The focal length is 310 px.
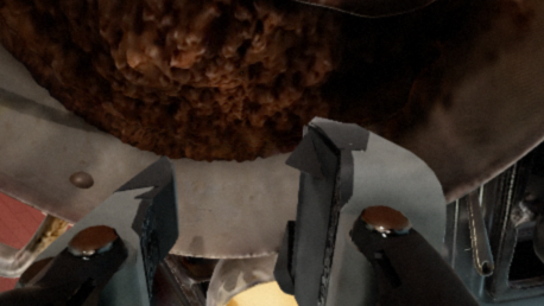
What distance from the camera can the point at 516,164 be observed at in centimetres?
35.1

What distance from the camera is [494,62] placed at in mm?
165

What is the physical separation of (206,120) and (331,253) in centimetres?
15.3

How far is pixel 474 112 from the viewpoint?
6.30 inches

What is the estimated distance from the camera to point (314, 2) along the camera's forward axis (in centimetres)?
14.3

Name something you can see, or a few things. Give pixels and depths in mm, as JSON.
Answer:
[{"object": "spatula", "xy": [485, 254], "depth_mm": 416}]

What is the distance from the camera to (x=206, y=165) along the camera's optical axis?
0.704 ft

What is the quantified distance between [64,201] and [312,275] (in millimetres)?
127

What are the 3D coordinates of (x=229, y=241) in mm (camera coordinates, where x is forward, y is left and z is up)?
(164, 23, -46)

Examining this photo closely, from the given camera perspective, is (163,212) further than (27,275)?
Yes

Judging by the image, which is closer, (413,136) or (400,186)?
(400,186)

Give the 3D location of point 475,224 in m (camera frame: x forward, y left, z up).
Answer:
(0.390, -0.235, -0.083)

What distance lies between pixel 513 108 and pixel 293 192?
4.35 inches

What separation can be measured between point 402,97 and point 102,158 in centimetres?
18.2

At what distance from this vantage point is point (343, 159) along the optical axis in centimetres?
6.6

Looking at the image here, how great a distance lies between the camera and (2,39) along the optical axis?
0.558 ft

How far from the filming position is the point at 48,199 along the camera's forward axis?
0.140m

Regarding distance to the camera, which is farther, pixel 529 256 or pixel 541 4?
pixel 529 256
